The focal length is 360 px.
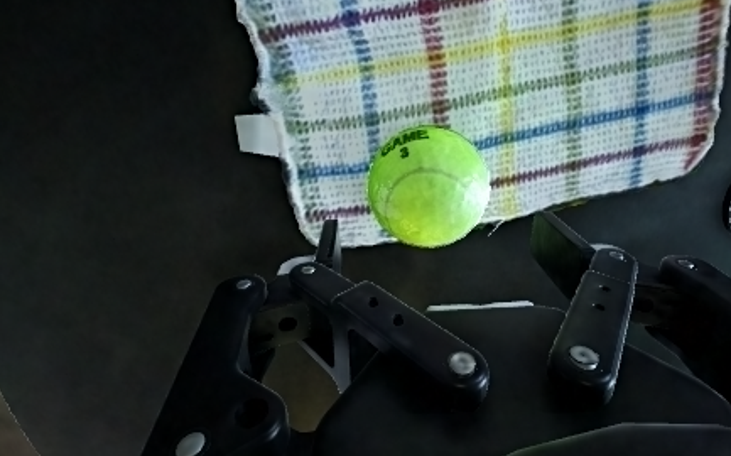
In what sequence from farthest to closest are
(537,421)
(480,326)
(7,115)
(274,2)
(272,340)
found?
1. (7,115)
2. (274,2)
3. (272,340)
4. (480,326)
5. (537,421)

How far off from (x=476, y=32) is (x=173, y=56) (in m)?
0.175

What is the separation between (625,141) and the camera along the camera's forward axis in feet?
0.743

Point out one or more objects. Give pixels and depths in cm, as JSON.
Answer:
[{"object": "tennis ball", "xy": [422, 171], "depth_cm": 17.0}]

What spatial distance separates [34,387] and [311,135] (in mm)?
303

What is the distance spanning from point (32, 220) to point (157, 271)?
8.1 centimetres

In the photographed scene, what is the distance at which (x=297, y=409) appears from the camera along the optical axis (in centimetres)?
33.3

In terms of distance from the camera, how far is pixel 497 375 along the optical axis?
0.079 m

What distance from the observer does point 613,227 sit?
25.9 centimetres

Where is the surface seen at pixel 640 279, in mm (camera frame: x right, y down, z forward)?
(88, 16, 111)

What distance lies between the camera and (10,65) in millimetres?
208

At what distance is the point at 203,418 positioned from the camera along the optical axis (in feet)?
0.234

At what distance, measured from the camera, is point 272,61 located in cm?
20.1

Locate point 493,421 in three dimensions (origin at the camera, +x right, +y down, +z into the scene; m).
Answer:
(0.025, 0.036, 0.070)

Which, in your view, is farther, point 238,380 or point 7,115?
point 7,115

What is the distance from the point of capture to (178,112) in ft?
0.722

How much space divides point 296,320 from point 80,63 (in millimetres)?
208

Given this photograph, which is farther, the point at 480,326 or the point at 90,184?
the point at 90,184
